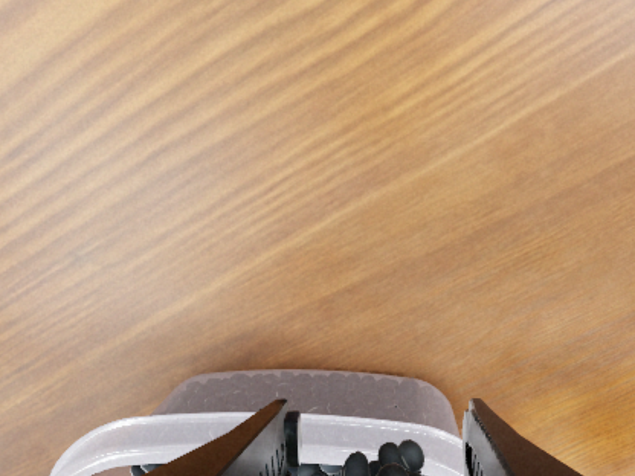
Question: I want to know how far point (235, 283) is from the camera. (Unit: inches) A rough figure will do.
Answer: 9 inches

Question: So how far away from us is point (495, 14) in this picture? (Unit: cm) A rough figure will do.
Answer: 19 centimeters

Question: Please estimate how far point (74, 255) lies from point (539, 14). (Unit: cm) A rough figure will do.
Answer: 21 centimeters

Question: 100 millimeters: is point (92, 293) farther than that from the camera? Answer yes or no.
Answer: yes

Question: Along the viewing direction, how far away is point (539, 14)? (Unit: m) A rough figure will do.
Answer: 0.19 meters

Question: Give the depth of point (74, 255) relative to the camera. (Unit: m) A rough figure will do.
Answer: 0.25 meters

